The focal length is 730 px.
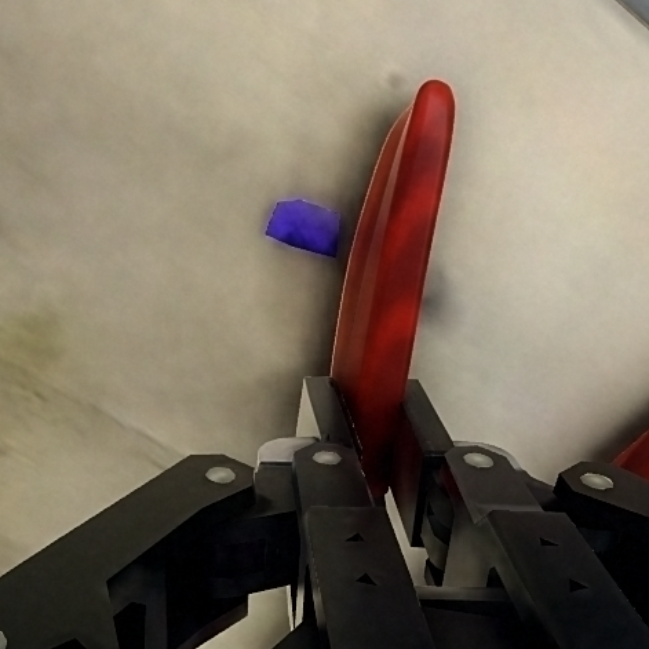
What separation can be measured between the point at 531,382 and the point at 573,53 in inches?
2.88

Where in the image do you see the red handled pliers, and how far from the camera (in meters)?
[430,119], 0.139 meters

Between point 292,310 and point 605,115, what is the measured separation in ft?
0.255

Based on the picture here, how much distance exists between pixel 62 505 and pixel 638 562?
0.133 m

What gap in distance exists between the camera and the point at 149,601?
0.325 feet

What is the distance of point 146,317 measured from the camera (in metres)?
0.168

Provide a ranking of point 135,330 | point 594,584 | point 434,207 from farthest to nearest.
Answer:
point 135,330 > point 434,207 > point 594,584

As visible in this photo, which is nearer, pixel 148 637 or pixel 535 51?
pixel 148 637

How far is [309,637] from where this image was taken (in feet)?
0.287

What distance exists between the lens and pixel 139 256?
6.41 inches

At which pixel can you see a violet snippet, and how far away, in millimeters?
[305, 225], 162 millimeters

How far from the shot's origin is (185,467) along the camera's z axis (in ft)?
0.386

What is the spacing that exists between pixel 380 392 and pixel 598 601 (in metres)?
0.073

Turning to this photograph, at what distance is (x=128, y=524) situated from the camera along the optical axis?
3.98 inches

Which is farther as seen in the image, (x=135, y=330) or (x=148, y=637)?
(x=135, y=330)

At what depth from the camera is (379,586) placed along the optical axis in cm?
8.6

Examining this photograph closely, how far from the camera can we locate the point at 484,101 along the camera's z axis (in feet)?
0.527

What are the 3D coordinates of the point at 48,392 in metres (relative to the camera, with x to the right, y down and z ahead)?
(-0.067, 0.016, 0.171)

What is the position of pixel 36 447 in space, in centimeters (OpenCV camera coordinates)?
(-7.2, 3.1, 17.5)
